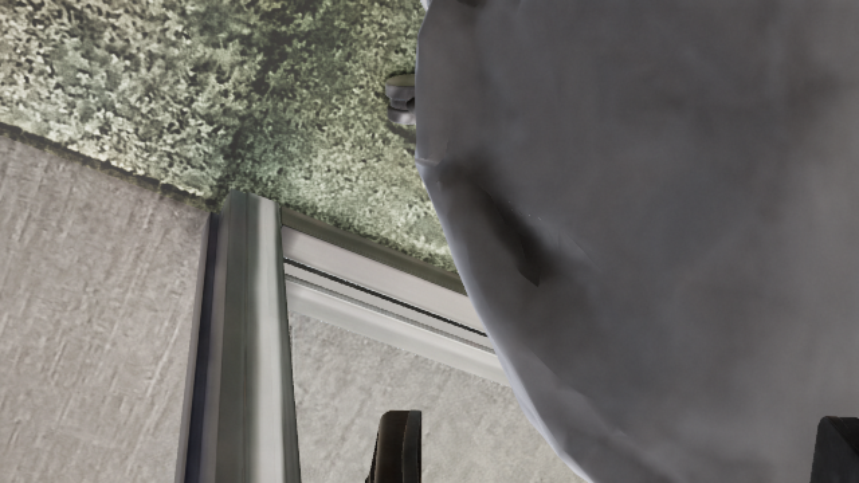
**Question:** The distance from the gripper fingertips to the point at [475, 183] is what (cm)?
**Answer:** about 11.1 centimeters

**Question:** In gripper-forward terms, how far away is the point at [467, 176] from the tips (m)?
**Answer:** about 0.109 meters

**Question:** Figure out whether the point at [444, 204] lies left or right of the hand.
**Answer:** left

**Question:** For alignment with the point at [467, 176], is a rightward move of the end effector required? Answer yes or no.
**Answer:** no

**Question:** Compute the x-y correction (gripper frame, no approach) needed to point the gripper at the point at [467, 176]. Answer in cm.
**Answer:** 1.9 centimeters to the left / 2.6 centimeters up

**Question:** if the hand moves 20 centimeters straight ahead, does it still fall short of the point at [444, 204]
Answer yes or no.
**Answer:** no

